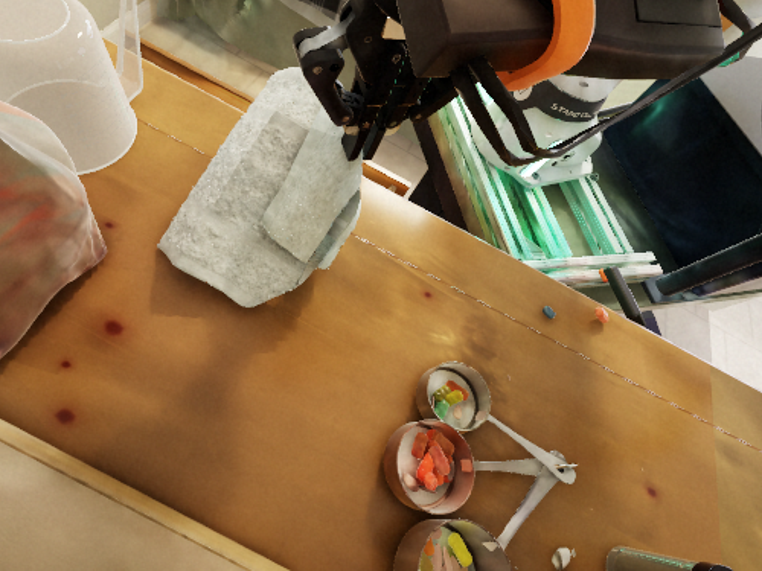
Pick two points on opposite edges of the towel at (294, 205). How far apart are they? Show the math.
True span ≈ 14.8 cm
Endpoints: (216, 152), (345, 239)
Span in pixels = √((345 - 216)² + (239 - 152)²) = 156 px
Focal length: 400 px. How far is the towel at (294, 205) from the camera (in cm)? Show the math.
Distance from the camera = focal length · true span / span in pixels = 400 · 14.8 / 156 = 37.9 cm
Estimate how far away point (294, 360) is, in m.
0.37
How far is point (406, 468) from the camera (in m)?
0.35
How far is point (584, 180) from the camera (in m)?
0.68
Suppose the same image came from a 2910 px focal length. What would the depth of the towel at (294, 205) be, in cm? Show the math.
Distance from the camera = focal length · true span / span in pixels = 2910 · 14.8 / 156 = 276.1 cm
